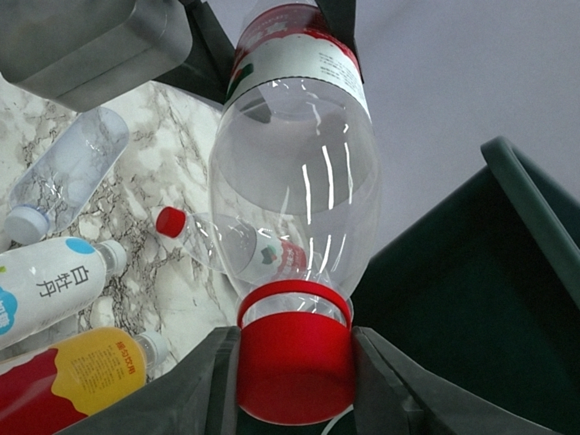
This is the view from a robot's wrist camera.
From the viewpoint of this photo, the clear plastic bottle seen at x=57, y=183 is 426 millimeters away.
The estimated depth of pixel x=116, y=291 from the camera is 478 millimeters.
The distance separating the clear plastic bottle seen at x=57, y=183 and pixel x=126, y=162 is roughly 169 millimeters.
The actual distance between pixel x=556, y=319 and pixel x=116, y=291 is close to 373 millimeters.
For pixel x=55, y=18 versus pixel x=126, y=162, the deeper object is pixel x=126, y=162.
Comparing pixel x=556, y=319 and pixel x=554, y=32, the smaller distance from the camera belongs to pixel x=556, y=319.
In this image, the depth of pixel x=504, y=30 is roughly 682 millimeters.
